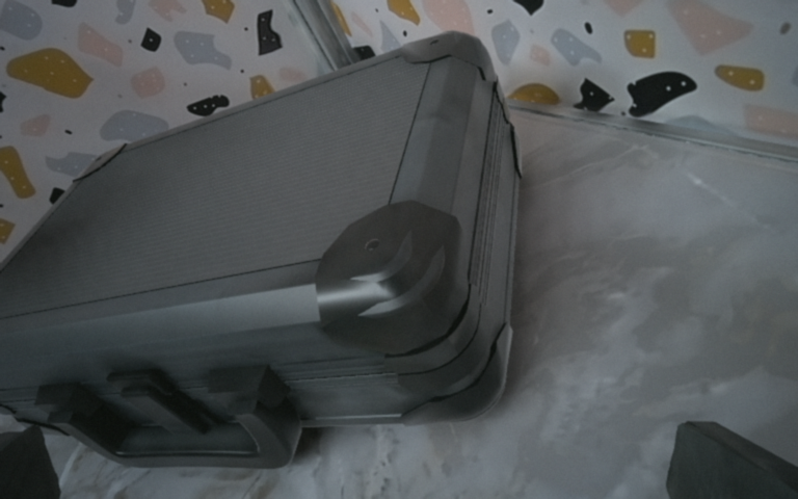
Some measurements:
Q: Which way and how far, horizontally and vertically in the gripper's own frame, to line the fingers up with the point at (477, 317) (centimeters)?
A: It's 3.7 centimeters to the right and 5.6 centimeters down in the gripper's frame.
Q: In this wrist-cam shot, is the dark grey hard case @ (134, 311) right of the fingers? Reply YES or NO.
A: NO
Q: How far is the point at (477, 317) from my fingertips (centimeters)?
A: Close to 14.5 centimeters.
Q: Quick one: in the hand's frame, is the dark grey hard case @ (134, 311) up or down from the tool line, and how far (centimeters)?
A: Go 6.9 centimeters down.
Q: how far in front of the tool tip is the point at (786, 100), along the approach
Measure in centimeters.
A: 24.6 centimeters or so.
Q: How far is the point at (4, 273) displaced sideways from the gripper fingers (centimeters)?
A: Approximately 24.8 centimeters to the left.
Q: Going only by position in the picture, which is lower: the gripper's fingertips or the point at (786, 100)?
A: In the picture, the gripper's fingertips appear lower than the point at (786, 100).
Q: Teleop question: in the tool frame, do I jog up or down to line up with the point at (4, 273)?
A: In the gripper's frame, pointing straight at the point at (4, 273) requires the gripper to move down.
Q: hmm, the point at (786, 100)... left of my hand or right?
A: Easy: right.
